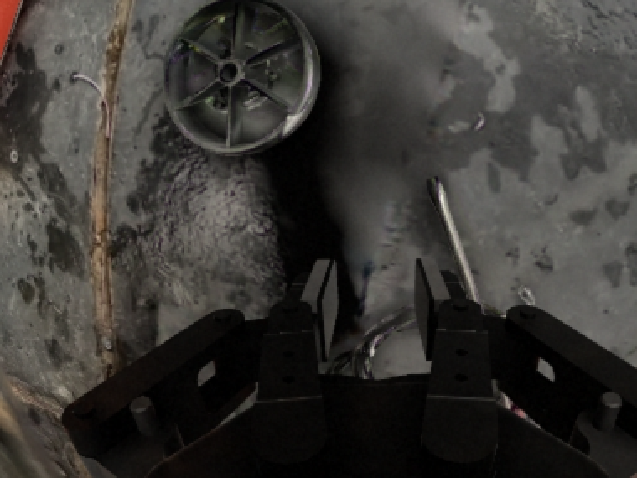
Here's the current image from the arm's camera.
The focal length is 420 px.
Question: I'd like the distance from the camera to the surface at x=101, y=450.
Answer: 7 cm

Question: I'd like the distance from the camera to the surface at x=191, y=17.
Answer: 24 cm

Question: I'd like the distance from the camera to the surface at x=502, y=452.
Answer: 6 cm

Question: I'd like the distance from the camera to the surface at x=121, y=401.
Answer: 8 cm

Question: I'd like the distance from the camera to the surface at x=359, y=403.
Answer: 8 cm

